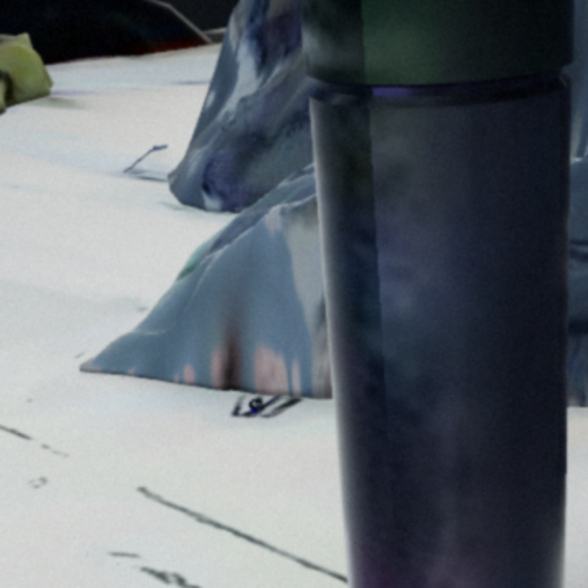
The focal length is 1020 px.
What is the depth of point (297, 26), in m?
0.92
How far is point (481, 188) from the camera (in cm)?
23.1
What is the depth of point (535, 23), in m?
0.22
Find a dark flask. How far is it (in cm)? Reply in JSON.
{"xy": [430, 199], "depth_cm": 23.1}
